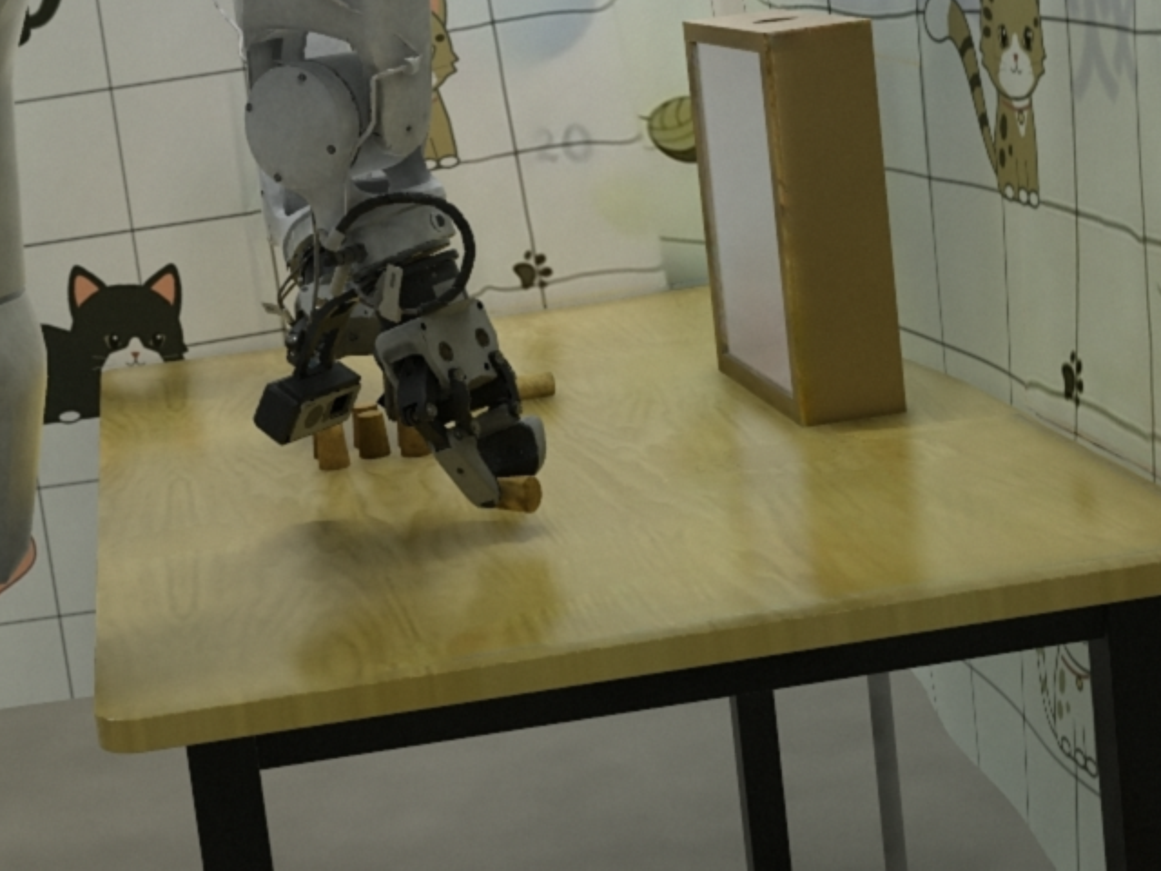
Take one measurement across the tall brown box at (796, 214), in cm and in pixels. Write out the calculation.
Physical span: about 30.2 cm
Edges: (775, 9), (818, 424)
Span in the image = sqrt((818 - 775)^2 + (424 - 9)^2) = 417 px
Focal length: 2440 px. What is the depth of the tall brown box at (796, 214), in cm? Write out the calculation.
Distance = focal length * physical span / span in the image = 2440 * 30.2 / 417 = 176.7 cm
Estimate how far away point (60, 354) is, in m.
2.193
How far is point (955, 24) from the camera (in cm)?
167.1
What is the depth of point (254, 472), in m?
1.718
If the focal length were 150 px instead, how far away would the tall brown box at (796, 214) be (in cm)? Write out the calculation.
Distance = focal length * physical span / span in the image = 150 * 30.2 / 417 = 10.9 cm
